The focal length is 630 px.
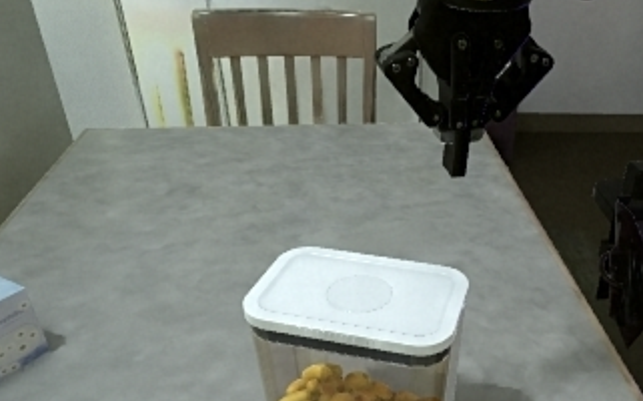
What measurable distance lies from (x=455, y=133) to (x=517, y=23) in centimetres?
8.5

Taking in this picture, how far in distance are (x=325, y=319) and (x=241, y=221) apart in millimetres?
503

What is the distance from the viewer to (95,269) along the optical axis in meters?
0.845

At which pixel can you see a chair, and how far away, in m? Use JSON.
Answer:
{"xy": [327, 35], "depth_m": 1.573}

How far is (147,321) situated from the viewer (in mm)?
738

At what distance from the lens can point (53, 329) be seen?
737 millimetres

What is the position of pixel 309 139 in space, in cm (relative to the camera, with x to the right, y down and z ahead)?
(-1.1, -10.8, 121.9)

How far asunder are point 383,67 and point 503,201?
23.52 inches

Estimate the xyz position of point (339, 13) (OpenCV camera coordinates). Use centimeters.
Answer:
(5.9, -42.9, 155.7)

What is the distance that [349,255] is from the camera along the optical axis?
0.527m

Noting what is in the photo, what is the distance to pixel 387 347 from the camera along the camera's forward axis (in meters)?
0.426

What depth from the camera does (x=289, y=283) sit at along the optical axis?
1.636 feet

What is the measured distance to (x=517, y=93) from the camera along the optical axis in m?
0.441

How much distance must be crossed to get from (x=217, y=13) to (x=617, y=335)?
4.616ft

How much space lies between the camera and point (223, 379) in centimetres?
63.9
